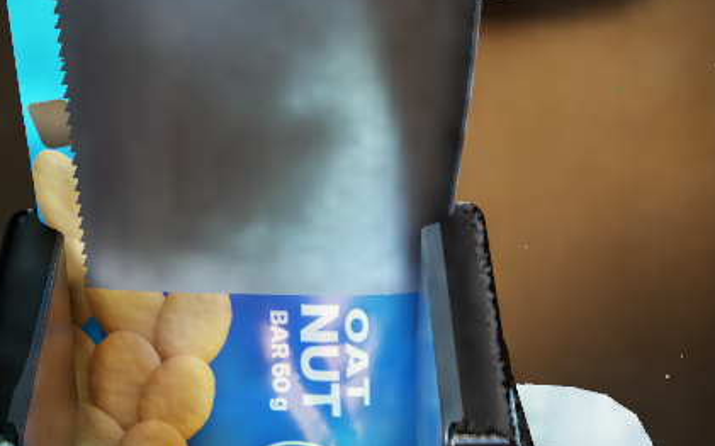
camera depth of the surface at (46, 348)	14cm.
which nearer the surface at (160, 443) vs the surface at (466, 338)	The surface at (466, 338).
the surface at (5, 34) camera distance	22cm.
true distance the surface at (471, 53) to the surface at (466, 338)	3cm.
